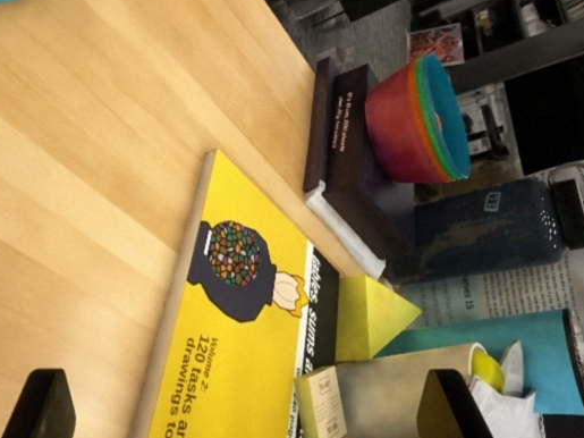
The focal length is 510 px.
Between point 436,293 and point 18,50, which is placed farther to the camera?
point 436,293

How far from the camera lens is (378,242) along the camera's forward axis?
535 millimetres

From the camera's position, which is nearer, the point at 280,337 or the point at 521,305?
the point at 280,337

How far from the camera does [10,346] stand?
21.2 centimetres

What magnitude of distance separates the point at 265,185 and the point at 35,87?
8.35 inches

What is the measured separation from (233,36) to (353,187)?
0.548 feet

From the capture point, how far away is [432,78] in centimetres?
54.6

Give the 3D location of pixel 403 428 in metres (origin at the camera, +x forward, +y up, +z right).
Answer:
(0.395, -0.155, 0.081)

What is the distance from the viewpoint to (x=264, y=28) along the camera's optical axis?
1.605 feet

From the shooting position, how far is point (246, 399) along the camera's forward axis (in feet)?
1.07

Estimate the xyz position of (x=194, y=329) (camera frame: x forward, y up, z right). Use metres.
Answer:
(0.296, -0.064, -0.057)

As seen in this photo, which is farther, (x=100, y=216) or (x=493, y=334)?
(x=493, y=334)

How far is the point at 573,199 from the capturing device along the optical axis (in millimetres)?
518

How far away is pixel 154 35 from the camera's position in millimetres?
343

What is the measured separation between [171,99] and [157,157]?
50 mm

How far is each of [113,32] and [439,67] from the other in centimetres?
34.6

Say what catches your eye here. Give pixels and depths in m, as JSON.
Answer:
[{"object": "yellow wedge", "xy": [360, 304], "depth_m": 0.466}, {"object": "dark rectangular block", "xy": [365, 187], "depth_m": 0.464}, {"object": "dark water bottle", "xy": [529, 207], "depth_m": 0.525}, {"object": "blue bowl", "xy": [446, 100], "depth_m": 0.561}, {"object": "yellow book", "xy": [235, 361], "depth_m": 0.324}]

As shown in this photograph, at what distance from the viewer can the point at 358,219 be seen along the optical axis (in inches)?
19.80
